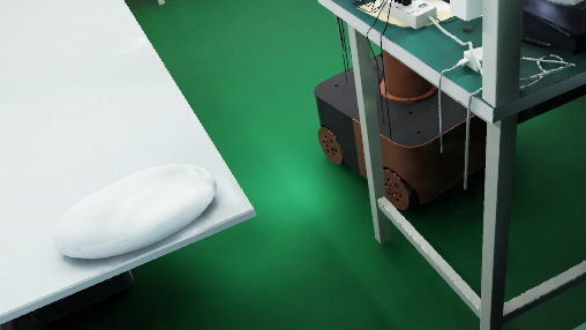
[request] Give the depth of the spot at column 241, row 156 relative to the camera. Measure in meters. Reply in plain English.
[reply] The scene depth at the spot at column 241, row 156 is 2.25 m.
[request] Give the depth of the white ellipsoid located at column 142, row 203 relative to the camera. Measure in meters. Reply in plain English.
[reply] The scene depth at the white ellipsoid located at column 142, row 203 is 0.80 m.
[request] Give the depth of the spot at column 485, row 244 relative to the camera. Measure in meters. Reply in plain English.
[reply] The scene depth at the spot at column 485, row 244 is 1.14 m.
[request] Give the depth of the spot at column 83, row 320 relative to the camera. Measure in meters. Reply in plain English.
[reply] The scene depth at the spot at column 83, row 320 is 1.74 m.
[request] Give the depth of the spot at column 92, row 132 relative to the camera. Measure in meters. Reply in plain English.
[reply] The scene depth at the spot at column 92, row 132 is 1.08 m.
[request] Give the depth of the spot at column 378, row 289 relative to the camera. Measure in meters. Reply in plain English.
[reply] The scene depth at the spot at column 378, row 289 is 1.62 m.
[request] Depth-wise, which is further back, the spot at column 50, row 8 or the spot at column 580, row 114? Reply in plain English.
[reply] Of the spot at column 50, row 8 and the spot at column 580, row 114, the one farther from the camera is the spot at column 580, row 114.
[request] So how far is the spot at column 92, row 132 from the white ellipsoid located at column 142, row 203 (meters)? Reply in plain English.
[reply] The distance separating the spot at column 92, row 132 and the white ellipsoid located at column 142, row 203 is roughly 0.34 m.
